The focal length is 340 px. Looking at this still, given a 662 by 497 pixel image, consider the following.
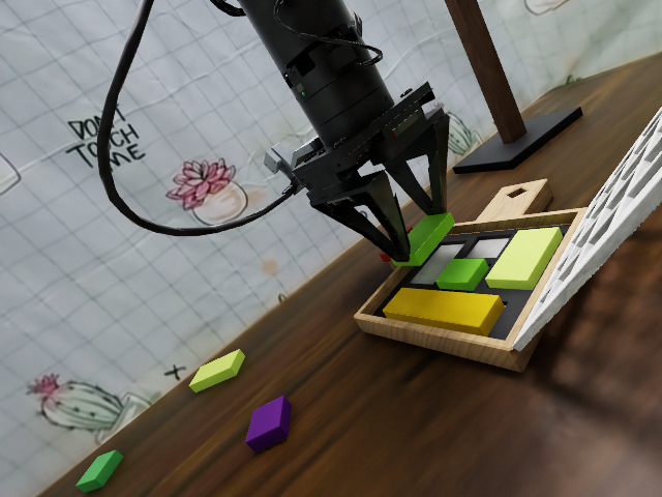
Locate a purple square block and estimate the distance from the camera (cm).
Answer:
[270, 421], 22.6 cm

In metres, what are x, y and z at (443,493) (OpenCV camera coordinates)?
(0.048, 0.104, 0.143)

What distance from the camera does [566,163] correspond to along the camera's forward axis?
32.5 cm

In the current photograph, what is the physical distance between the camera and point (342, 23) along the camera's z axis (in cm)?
20.0

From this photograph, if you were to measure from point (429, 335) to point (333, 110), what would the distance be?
0.15m

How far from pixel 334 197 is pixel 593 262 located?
0.15m

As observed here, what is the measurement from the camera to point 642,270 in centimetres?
18.0

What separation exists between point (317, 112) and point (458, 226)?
0.535 feet

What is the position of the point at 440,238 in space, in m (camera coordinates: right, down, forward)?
(0.086, -0.008, 0.265)

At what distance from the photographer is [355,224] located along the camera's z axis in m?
0.25

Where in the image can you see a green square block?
(462, 275)

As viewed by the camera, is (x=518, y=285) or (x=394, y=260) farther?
(x=394, y=260)

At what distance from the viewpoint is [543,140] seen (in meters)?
0.38

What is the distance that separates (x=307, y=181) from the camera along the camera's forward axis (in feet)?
0.78

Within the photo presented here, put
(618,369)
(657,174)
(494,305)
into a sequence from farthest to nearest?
1. (494,305)
2. (618,369)
3. (657,174)

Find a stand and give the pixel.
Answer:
(524, 144)

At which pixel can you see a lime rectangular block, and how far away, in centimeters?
(214, 370), 34.1 centimeters

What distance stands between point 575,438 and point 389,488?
0.08m

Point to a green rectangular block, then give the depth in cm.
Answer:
(418,236), 26.8 cm

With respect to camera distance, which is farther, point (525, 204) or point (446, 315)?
point (525, 204)

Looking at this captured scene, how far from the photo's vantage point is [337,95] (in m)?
0.21

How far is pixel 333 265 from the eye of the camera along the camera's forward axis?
1.433 ft
